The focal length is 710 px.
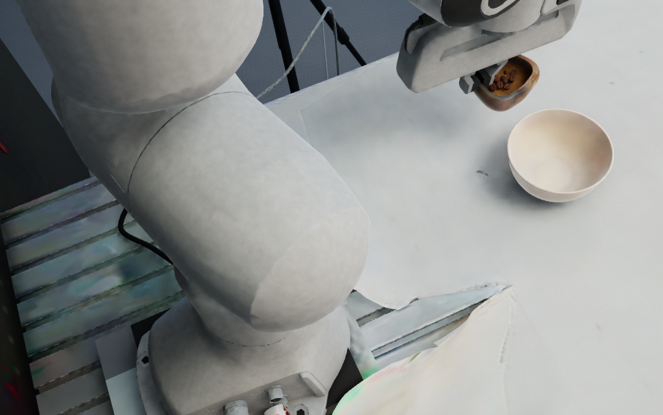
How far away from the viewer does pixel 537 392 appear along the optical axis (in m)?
0.731

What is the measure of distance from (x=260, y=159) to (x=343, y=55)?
1646 millimetres

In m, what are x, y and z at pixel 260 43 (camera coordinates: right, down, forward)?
(-0.204, -0.472, 2.038)

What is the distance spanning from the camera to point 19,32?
7.065 ft

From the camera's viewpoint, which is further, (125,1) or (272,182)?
(272,182)

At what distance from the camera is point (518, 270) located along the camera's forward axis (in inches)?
31.50

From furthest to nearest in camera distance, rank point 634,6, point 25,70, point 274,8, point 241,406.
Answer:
point 25,70, point 274,8, point 634,6, point 241,406

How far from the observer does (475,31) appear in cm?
69.2

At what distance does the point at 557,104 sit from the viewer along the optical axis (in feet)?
2.993

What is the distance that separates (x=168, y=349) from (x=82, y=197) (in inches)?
13.02

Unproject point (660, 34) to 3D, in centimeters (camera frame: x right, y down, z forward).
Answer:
(44.3, -23.4, 95.4)

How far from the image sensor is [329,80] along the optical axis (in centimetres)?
96.9

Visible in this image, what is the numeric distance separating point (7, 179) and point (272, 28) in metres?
1.137

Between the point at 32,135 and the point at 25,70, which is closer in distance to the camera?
the point at 32,135

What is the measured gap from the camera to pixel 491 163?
0.876 m

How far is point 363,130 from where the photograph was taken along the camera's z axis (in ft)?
3.021

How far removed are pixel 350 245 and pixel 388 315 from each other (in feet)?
1.363
